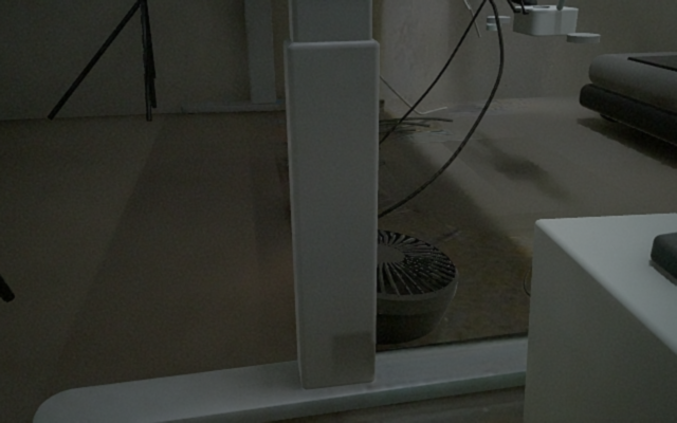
1. Quick one: depth of the point at (664, 30) (centimeters)?
209 centimeters
2. What's the depth to the point at (333, 160) (centimeters)?
54 centimeters
3. Less than 55 centimeters between the lens and the point at (287, 202)? True or false?
false
